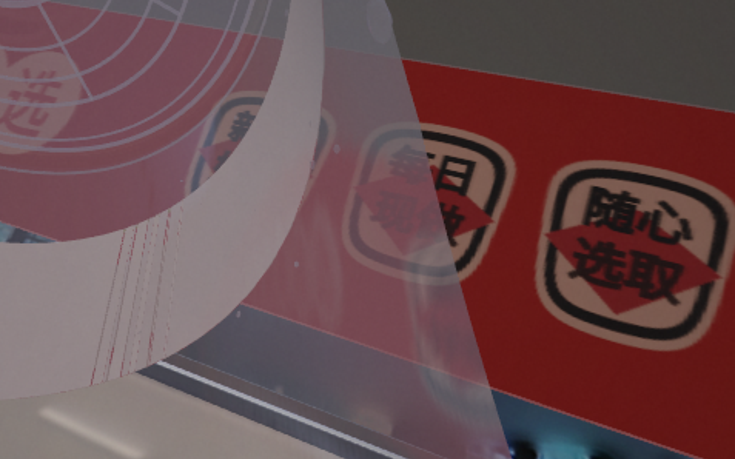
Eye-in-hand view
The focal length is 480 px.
Seen from the camera, the point at (53, 378) lies at a depth of 7.6 inches.
The z-distance from the camera to the point at (63, 311) is 8.6 inches.
The point at (116, 351) and the point at (33, 308) sit about 2.5 inches from each other.
The point at (73, 319) has a depth from the camera of 8.5 inches.
The estimated distance from the point at (139, 247) to the point at (53, 378) is 3.1 inches.
The range from the camera to the point at (31, 361) is 7.8 inches.
